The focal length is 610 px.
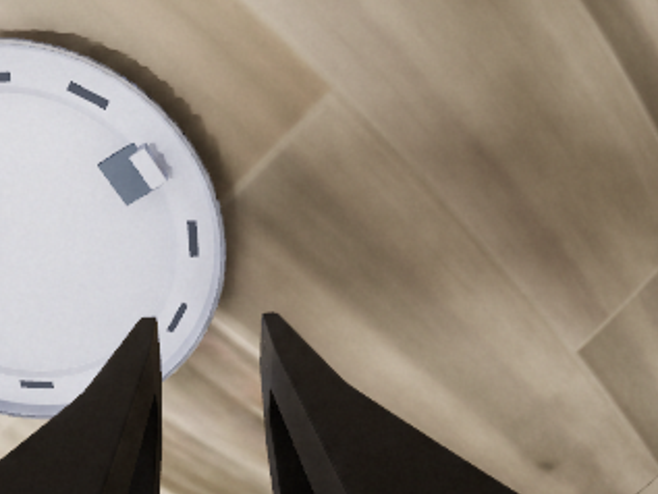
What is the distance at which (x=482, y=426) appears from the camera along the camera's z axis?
0.708 ft

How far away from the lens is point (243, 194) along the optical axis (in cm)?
15.4

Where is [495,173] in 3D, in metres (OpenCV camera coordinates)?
(0.048, -0.020, 0.168)

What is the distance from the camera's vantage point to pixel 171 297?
0.519 feet

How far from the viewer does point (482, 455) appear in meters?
0.224

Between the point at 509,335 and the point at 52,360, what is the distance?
145mm

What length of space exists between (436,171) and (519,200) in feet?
0.098

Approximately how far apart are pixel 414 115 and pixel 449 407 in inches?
4.17

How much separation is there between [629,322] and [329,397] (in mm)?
176

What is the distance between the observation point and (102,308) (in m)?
0.157

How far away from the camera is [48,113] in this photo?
5.11 inches

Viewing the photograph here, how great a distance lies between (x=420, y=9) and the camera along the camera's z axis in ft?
0.466

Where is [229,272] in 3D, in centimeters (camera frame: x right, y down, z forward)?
(-2.7, 0.7, 16.3)

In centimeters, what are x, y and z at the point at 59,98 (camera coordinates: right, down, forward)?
(-6.2, -3.5, 12.8)

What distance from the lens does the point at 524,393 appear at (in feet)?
0.698

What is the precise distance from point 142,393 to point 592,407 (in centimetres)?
20.4

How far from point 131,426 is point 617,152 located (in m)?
0.163

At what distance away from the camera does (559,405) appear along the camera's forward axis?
0.222 metres
